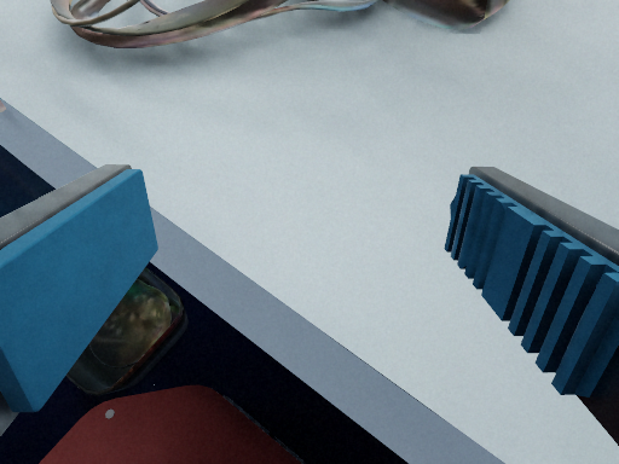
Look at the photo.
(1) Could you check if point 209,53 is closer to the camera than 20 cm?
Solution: No.
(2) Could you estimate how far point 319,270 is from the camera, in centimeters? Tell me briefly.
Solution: Depth: 17.5 cm.
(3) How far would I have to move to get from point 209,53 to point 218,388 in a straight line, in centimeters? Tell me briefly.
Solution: My estimate is 76.6 cm.
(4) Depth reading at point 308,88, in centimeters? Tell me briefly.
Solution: Depth: 24.6 cm.
